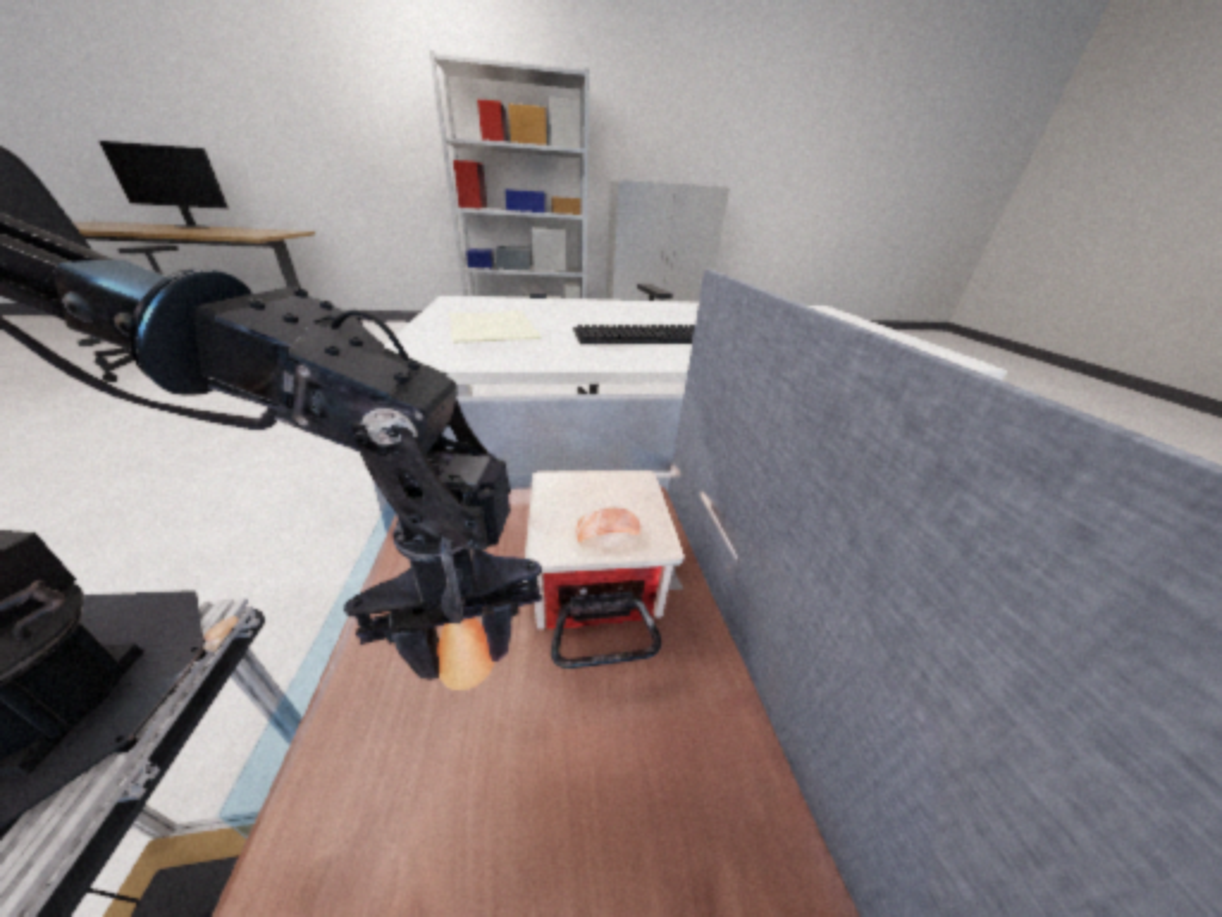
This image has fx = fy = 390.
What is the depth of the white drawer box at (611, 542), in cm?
37.0
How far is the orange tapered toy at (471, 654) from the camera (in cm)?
22.6
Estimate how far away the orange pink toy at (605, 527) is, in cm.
36.0
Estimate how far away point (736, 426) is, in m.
0.399
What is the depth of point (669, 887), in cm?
25.0
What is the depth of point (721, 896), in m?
0.248
